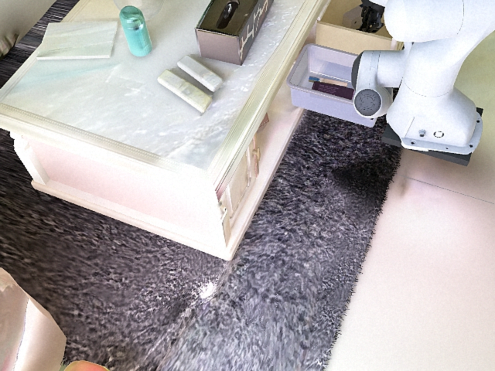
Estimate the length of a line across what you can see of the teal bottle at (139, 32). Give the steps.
Physical size ≈ 6.0 cm
Edge pixels: (126, 37), (147, 30)
Size in pixels = √((147 - 126)² + (37 - 30)²) = 22 px
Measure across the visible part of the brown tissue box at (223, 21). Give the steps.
Physical size ≈ 16.0 cm
Edge pixels: (204, 12), (255, 37)
Size in pixels = √((255 - 204)² + (37 - 12)²) = 57 px
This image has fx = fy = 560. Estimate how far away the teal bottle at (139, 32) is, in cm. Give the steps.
Depth = focal length × physical size / size in pixels = 560 × 6.0 / 22 = 152.7 cm
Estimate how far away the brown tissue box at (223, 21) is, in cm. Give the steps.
Depth = focal length × physical size / size in pixels = 560 × 16.0 / 57 = 157.2 cm
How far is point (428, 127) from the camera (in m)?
1.285
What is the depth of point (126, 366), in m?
1.509
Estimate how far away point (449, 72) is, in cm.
116.8
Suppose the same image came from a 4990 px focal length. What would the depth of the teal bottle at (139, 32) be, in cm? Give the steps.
Depth = focal length × physical size / size in pixels = 4990 × 6.0 / 22 = 1360.9 cm
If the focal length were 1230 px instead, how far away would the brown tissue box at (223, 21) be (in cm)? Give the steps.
Depth = focal length × physical size / size in pixels = 1230 × 16.0 / 57 = 345.3 cm
